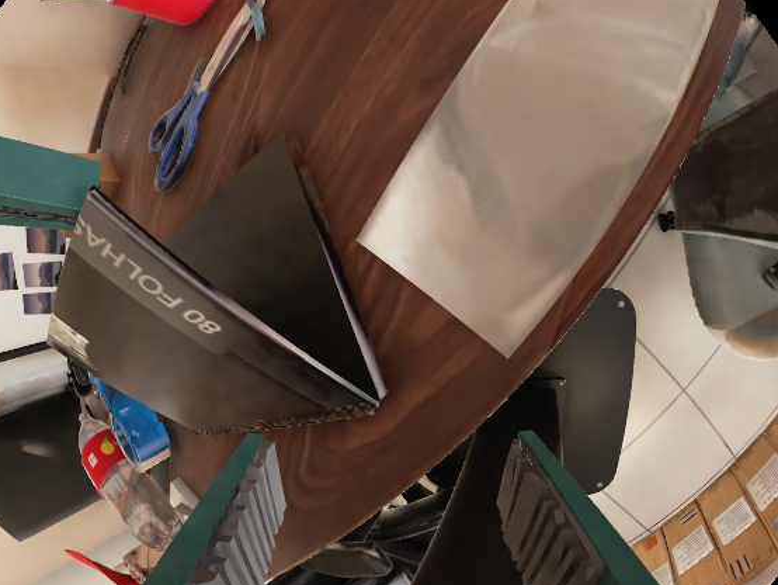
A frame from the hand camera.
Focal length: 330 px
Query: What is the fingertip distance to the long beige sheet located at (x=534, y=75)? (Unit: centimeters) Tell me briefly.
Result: It's 17 centimeters.
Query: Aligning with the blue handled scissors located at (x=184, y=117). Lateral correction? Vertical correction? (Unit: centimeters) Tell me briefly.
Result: 16 centimeters left and 17 centimeters up.
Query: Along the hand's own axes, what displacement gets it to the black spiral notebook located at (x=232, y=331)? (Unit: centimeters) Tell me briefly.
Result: It needs 6 centimeters left, 2 centimeters up and 5 centimeters forward.
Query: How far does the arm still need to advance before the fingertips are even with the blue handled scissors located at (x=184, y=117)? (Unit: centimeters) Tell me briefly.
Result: The blue handled scissors located at (x=184, y=117): 18 centimeters.
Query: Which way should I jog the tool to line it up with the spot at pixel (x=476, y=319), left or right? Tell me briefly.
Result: The answer is right.
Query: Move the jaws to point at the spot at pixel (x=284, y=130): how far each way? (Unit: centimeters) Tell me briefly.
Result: Correction is 6 centimeters left and 13 centimeters up.
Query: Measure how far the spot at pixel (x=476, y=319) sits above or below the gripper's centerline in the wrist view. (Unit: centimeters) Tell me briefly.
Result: Jog 2 centimeters up.
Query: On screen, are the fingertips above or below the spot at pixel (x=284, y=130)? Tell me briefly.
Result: In the photo, the fingertips are below the spot at pixel (x=284, y=130).
